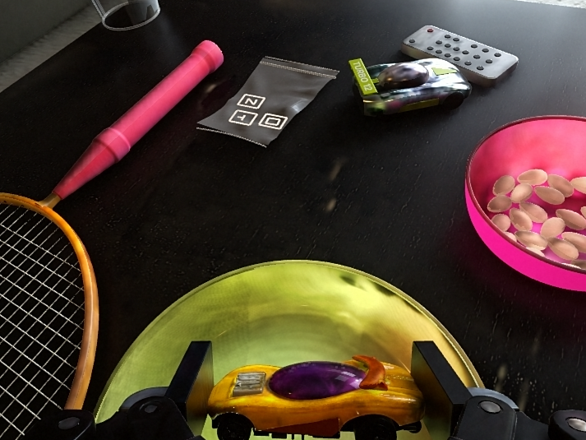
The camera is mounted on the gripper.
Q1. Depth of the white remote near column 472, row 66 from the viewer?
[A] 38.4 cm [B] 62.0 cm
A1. [A]

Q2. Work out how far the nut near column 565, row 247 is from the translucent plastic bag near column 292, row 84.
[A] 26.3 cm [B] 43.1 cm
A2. [A]

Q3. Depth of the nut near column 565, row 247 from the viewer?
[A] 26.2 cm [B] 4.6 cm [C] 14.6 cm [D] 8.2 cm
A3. [A]

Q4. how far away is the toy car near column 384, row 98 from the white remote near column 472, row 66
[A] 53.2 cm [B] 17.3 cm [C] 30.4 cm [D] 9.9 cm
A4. [D]

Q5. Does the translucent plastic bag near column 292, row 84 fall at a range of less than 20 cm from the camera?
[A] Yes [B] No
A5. [B]

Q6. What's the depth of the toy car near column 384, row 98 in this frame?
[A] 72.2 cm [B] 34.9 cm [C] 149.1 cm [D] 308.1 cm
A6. [B]

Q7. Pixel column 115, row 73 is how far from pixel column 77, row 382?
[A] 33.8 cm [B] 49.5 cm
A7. [A]

